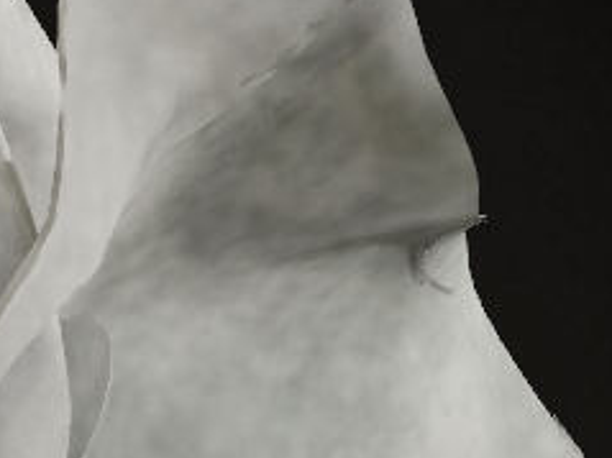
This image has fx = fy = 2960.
Measured from the camera, pixel column 467, row 426 is 8.8 inches away.
From the camera, pixel column 505, row 88 is more distant than pixel column 270, row 456 by 13.3 inches.
Measured from the camera, the farther of pixel column 462, row 236 and pixel column 231, row 111 is pixel column 462, row 236.
Pixel column 90, row 408 appears at a camera distance of 7.9 inches.
From the viewpoint of this photo, pixel column 126, row 185 is 7.0 inches away.
The distance of pixel column 462, row 236 from pixel column 467, row 426 is about 0.6 inches.
